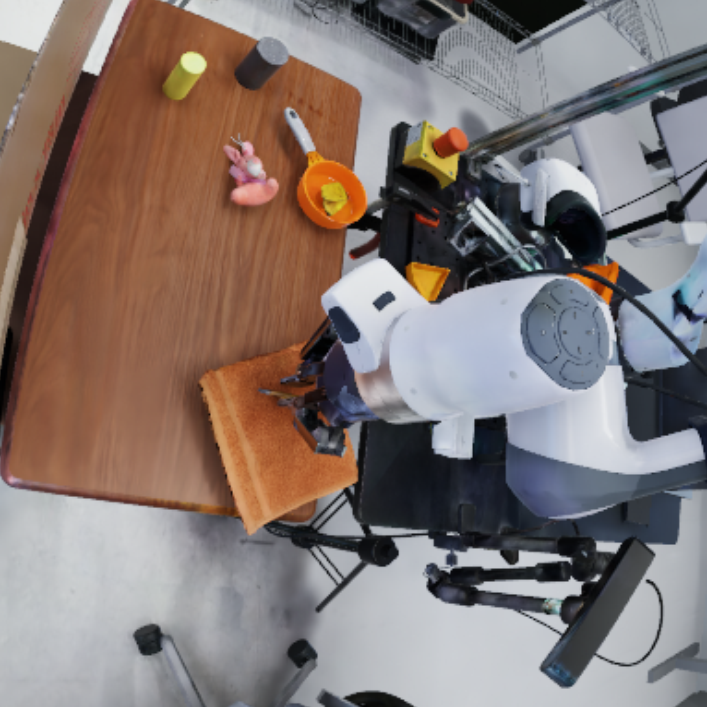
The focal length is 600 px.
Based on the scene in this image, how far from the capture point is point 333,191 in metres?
0.713

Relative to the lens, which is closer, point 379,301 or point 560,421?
point 560,421

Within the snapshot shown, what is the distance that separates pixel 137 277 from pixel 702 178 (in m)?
0.808

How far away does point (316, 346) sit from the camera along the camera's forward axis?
0.579 meters

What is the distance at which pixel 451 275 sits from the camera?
0.867m

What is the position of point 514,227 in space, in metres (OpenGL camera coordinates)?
(0.269, 0.214, -0.969)

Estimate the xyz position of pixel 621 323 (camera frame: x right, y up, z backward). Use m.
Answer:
(0.380, 0.048, -0.793)

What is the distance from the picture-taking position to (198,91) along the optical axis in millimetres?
656

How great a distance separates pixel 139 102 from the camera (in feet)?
1.999

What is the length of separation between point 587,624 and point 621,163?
69.44 inches

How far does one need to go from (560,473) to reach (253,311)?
38.5 cm

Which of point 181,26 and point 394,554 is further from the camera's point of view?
point 394,554

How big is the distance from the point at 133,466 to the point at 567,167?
794 millimetres

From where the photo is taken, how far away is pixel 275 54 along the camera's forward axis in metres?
0.654

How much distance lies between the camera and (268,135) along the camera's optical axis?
2.311ft

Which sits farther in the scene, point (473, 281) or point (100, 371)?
point (473, 281)

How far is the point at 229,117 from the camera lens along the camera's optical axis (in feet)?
2.218

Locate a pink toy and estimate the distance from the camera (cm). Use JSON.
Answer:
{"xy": [248, 194], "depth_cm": 64.5}
